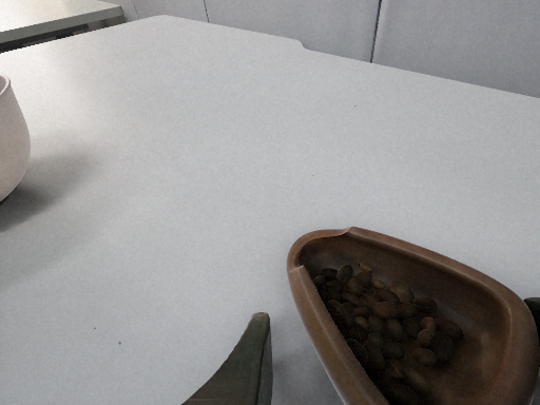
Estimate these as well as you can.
pixel column 159, row 228 left-right relation to gripper: left
required lateral move for pixel column 172, row 196: left
vertical aim offset for the coffee bean seen at column 402, row 293, gripper frame: up by 0.5 cm
lateral and vertical gripper move to pixel column 269, row 175: left by 5.1 cm, then up by 4.8 cm
